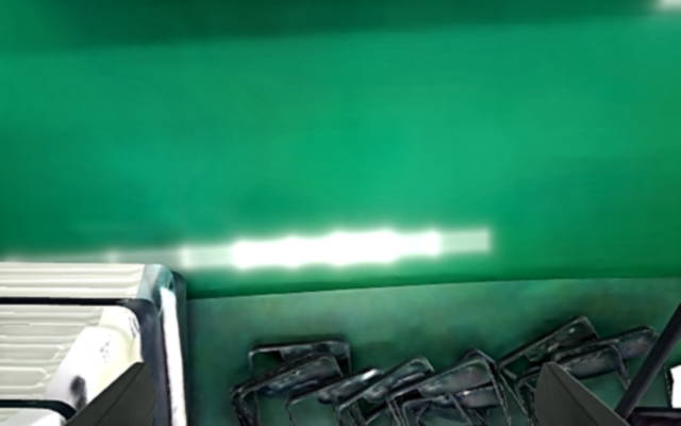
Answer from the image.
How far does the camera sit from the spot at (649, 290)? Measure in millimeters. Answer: 409 mm
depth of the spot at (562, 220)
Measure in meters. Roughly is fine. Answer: 0.41 m
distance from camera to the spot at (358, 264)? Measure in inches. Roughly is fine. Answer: 17 in
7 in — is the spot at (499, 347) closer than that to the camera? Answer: no
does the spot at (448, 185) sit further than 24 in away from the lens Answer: no
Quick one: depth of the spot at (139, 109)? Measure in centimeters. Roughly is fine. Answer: 39 cm
